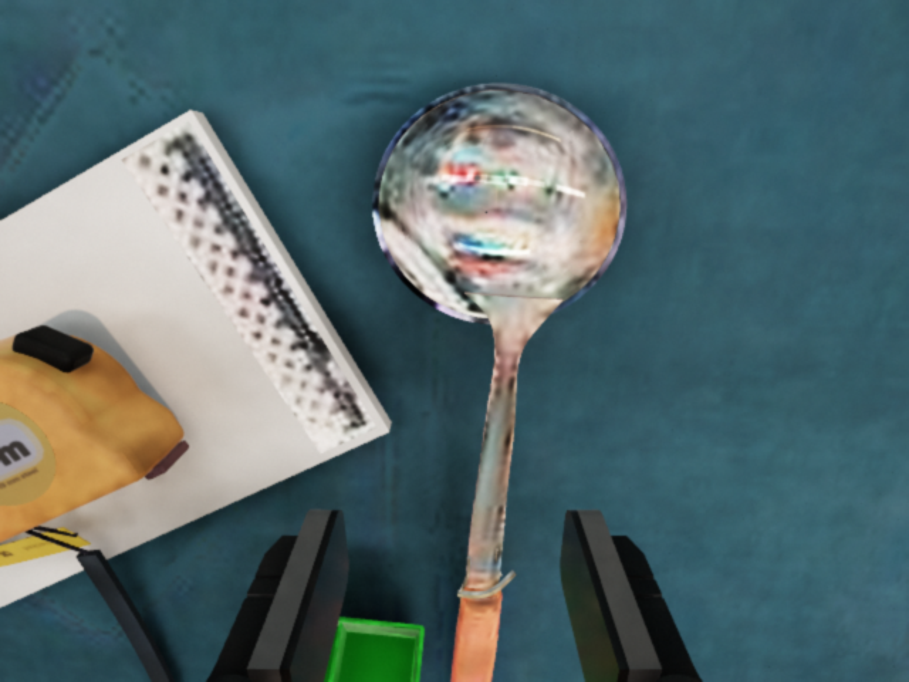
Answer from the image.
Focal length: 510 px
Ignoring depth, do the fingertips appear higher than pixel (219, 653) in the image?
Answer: Yes.
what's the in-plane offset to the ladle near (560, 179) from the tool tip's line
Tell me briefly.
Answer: 3.3 cm to the right and 6.9 cm up should do it.
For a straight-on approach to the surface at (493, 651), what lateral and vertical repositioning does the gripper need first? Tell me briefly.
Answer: Approximately 1.6 cm to the right and 11.3 cm down.
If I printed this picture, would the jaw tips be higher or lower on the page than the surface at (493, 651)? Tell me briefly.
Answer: In the picture, the jaw tips appear higher than the surface at (493, 651).
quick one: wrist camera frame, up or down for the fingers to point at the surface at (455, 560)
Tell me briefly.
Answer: Down.
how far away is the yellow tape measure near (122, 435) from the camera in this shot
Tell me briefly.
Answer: Approximately 16.2 cm.
